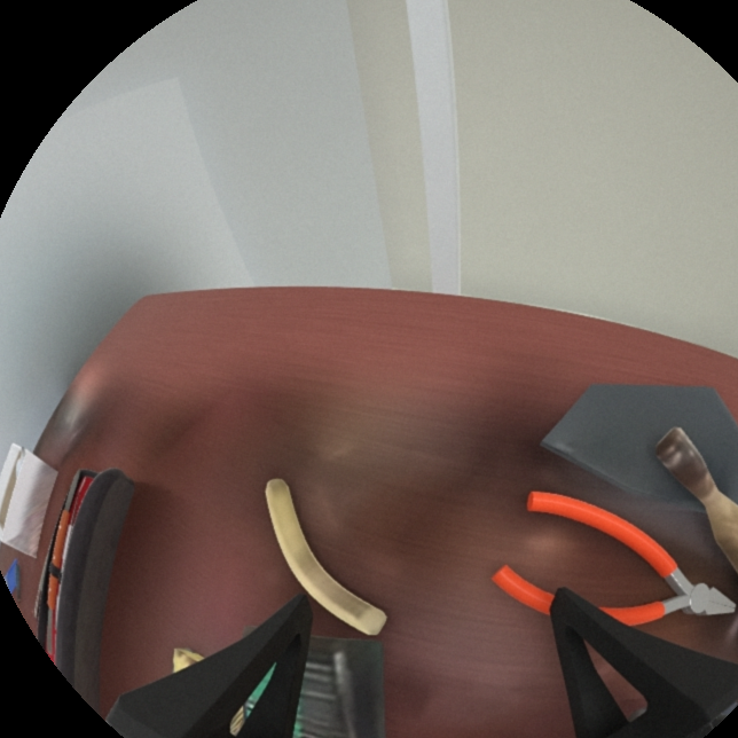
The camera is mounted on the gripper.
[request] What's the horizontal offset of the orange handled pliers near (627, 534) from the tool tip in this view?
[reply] 8.6 centimetres right to line up with the orange handled pliers near (627, 534).
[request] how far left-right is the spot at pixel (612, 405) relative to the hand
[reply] It comes to 10.2 centimetres right.
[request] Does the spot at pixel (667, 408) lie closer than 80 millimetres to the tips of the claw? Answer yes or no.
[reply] no
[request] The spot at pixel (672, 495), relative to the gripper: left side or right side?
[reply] Right.
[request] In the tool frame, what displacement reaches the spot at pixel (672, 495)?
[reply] Measured from the fingertips in gripper coordinates, the spot at pixel (672, 495) lies 12.3 centimetres right, 1.9 centimetres up and 2.7 centimetres forward.
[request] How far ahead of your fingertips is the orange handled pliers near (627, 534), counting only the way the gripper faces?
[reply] I'd say 1.6 centimetres.
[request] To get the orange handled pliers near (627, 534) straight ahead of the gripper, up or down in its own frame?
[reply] For pointing at the orange handled pliers near (627, 534), the required vertical shift in gripper coordinates is up.
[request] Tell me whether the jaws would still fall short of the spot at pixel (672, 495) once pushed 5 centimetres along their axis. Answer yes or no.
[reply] no
